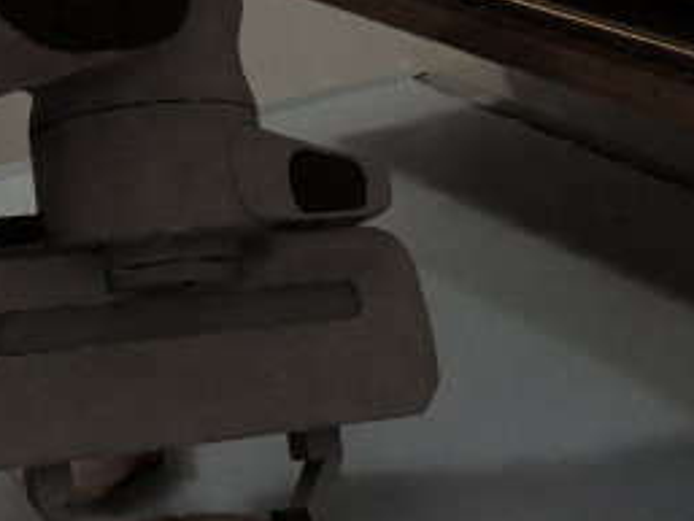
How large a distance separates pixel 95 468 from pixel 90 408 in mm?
75

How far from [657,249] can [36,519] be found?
410 mm

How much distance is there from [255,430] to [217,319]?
43mm

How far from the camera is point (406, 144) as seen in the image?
957 millimetres

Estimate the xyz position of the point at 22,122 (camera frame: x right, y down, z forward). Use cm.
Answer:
(-36.8, -15.7, 163.4)

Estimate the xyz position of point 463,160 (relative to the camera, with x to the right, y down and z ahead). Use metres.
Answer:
(0.073, -0.063, 0.937)

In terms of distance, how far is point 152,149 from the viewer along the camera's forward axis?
50.8 centimetres

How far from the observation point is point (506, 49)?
0.586 meters

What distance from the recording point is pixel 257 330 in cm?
54.0

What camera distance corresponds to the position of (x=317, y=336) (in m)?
0.549

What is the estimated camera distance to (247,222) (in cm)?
52.4

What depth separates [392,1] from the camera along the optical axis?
626mm

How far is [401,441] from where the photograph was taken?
0.641 meters

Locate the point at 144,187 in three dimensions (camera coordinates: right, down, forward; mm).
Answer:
(-71, -26, 506)

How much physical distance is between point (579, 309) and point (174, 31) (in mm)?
333

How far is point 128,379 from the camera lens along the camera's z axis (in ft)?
1.701
